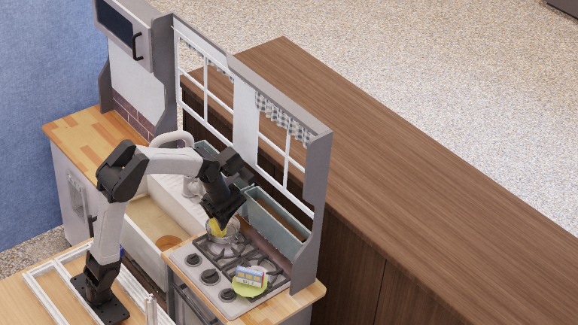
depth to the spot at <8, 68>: 2.56 m
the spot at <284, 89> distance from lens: 2.70 m
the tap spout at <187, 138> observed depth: 2.35 m
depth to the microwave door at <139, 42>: 2.36 m
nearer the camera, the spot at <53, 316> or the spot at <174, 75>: the spot at <53, 316>
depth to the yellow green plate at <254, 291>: 2.18 m
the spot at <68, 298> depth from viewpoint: 2.17 m
